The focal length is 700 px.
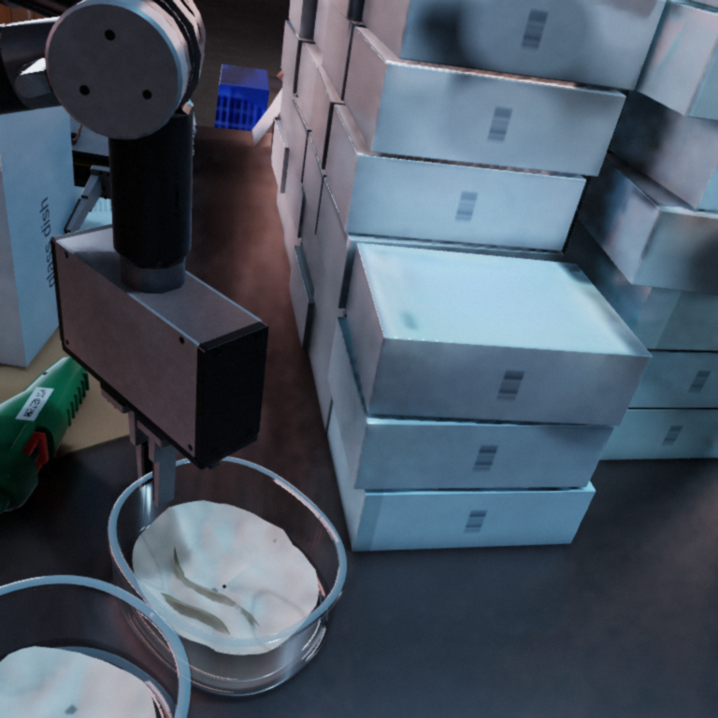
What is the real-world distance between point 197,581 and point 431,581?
0.173 meters

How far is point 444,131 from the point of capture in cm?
51.5

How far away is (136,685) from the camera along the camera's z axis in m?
0.337

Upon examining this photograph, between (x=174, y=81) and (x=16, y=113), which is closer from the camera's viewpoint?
(x=174, y=81)

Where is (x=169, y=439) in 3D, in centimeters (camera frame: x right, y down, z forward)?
(-11.1, 4.8, 41.0)

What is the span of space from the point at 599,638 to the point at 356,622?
0.588ft

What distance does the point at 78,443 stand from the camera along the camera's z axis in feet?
1.909

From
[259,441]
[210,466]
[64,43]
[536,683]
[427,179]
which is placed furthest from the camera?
[259,441]

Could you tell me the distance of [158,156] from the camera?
346 millimetres

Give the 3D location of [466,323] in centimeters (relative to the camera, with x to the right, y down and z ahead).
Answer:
(7.2, -2.4, 46.7)

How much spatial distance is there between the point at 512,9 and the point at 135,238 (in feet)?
1.004

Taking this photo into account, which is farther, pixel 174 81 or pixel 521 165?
pixel 521 165

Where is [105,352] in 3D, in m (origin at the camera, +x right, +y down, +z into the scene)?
(-0.156, -0.004, 0.430)

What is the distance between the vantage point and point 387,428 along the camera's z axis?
18.59 inches

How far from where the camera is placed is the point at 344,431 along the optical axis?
1.752 feet

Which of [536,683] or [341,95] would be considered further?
[341,95]

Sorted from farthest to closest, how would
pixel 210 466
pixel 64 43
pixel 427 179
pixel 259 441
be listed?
pixel 259 441, pixel 427 179, pixel 210 466, pixel 64 43

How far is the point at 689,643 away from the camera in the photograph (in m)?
0.516

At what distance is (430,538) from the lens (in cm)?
54.4

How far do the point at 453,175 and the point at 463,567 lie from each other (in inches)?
11.93

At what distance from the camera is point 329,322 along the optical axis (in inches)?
25.19

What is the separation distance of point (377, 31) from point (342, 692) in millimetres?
477

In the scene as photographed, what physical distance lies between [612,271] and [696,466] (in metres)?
0.229
